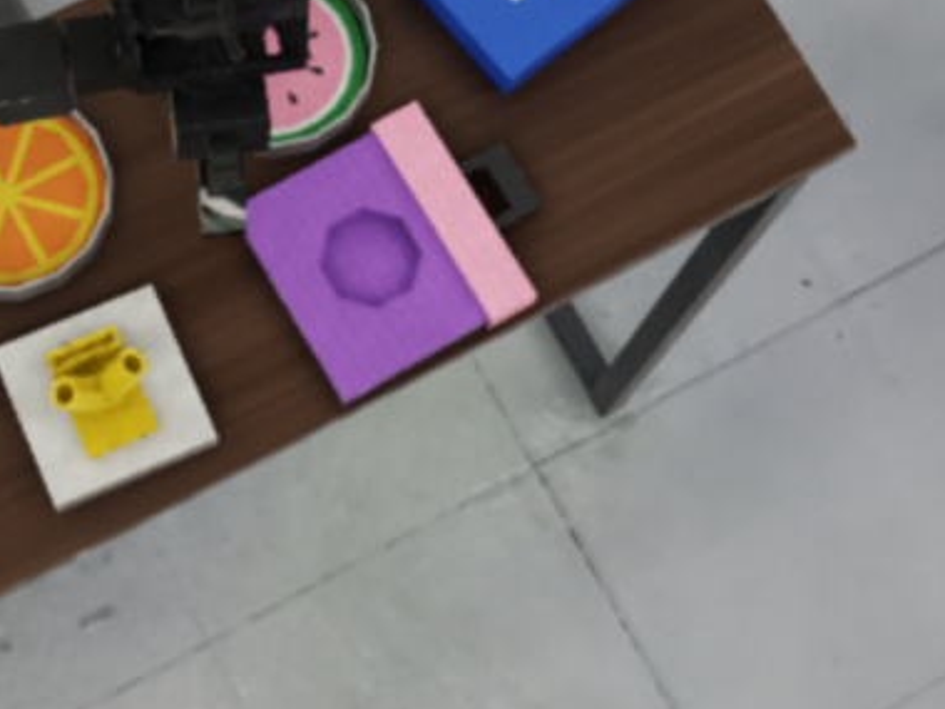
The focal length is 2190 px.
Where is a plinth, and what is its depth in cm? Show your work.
Location: (48, 444)
Edges: (24, 430), (186, 363)
Apparent size = sqrt((186 - 24)**2 + (430 - 363)**2) = 175 px
Real size ~ 11.0 cm
Depth = focal length * real size / apparent size = 2190 * 11.0 / 175 = 137.7 cm
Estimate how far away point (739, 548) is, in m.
2.336
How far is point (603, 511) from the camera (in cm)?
233.5
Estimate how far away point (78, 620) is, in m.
2.249
